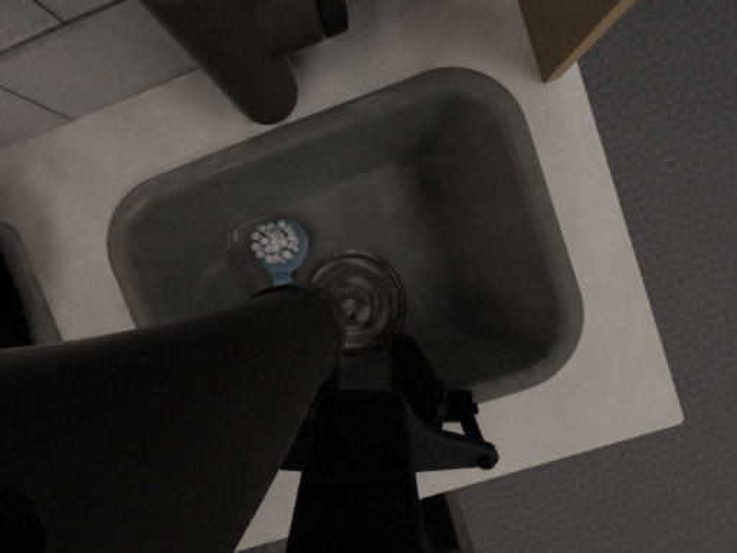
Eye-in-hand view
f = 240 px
Is the gripper's aim off the surface at (425, 262) by no more than 40 millimeters? Answer: No
Move the end effector until it points at the blue brush at (274, 236) — how far in each direction, sideways and vertical? Answer: 68 millimeters to the left and 49 millimeters up.
Which way is the surface at (433, 317), left or right of the gripper jaws? Answer: Right!
Relative to the gripper, is the surface at (305, 141) on the left? Answer: Yes
